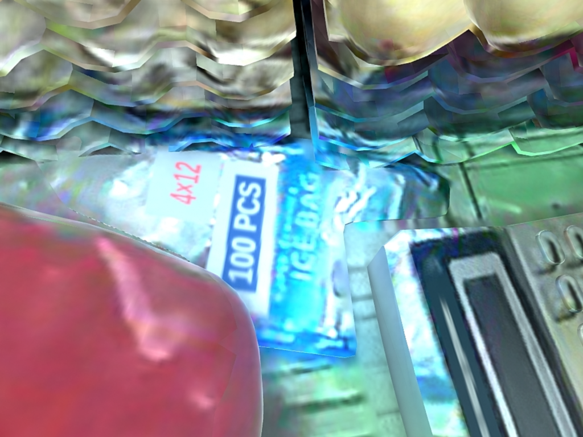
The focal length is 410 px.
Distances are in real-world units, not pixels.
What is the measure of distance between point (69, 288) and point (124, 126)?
114mm

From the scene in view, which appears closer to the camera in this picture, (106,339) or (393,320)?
(106,339)

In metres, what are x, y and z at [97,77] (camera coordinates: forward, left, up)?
(0.175, 0.083, 0.060)

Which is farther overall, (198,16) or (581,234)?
(581,234)

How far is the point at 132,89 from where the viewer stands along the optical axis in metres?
0.18

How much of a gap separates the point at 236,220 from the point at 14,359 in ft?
0.40

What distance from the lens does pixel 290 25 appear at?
0.15m

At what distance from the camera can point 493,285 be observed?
0.17 m

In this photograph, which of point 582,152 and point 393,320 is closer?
point 393,320

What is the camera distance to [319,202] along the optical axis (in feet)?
0.67

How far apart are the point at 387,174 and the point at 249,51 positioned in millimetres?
95

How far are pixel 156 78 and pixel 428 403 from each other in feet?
0.55

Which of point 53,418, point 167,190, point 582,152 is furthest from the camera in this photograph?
point 582,152

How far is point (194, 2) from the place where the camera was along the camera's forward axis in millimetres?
135

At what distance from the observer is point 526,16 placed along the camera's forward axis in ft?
0.53

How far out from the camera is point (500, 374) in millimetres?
153

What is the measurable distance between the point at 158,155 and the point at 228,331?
126mm

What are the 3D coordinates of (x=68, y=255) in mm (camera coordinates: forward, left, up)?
(108, 58, -10)

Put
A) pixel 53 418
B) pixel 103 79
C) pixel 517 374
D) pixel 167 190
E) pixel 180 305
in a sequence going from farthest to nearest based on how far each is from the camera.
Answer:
1. pixel 167 190
2. pixel 103 79
3. pixel 517 374
4. pixel 180 305
5. pixel 53 418

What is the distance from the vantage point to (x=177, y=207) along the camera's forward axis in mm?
203

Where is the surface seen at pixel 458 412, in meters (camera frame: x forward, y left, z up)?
(0.140, -0.057, -0.066)

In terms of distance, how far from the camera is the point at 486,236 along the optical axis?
183 millimetres

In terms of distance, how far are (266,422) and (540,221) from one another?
0.512 ft
